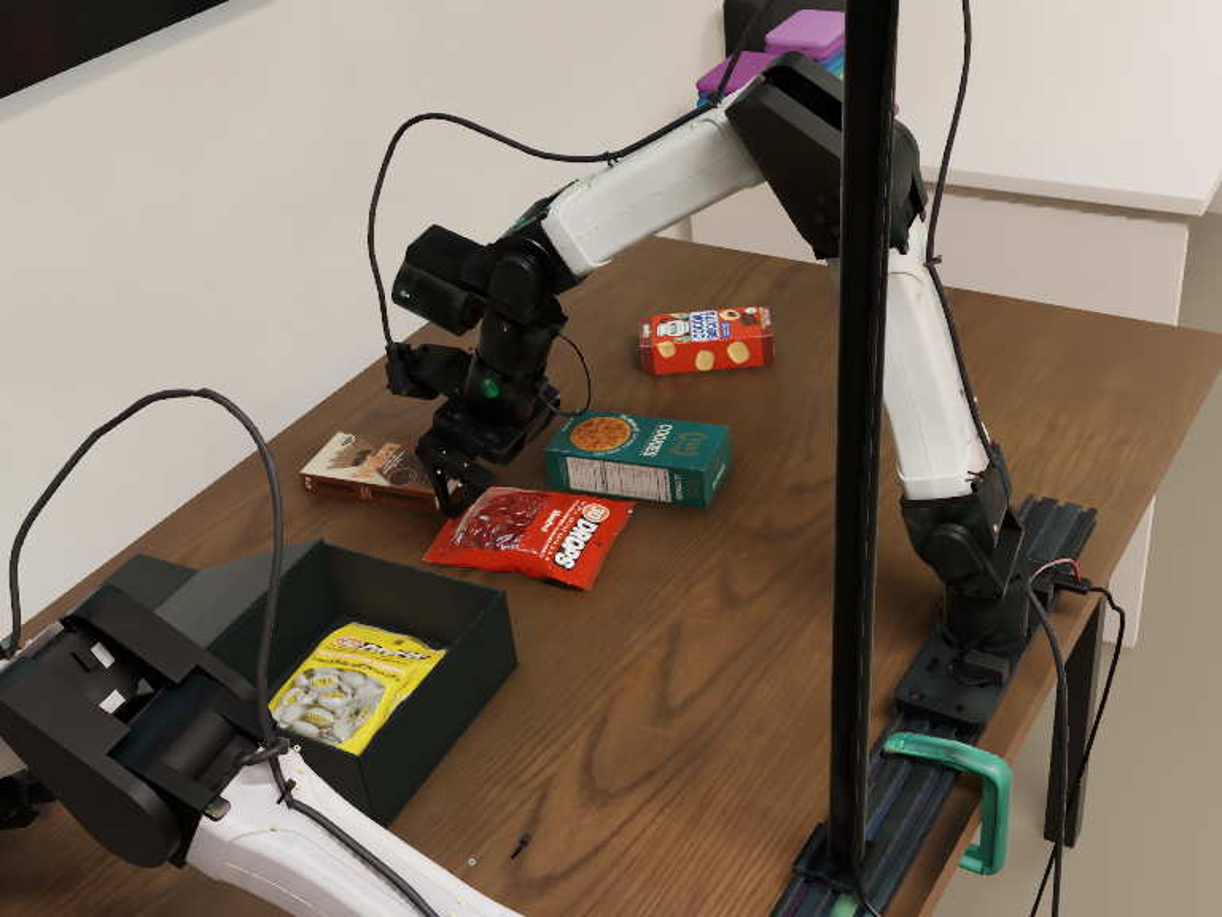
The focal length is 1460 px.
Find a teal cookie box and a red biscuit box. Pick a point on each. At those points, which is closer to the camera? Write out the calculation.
Teal cookie box: at (699, 470), depth ≈ 132.0 cm
Red biscuit box: at (694, 330), depth ≈ 154.9 cm
Depths: 132.0 < 154.9
Closer: teal cookie box
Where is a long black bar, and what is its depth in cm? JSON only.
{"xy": [864, 502], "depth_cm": 77.3}
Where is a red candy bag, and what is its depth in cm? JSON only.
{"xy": [502, 519], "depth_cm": 131.1}
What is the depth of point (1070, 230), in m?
1.90
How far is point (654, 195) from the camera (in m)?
1.00
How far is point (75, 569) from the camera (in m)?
1.43
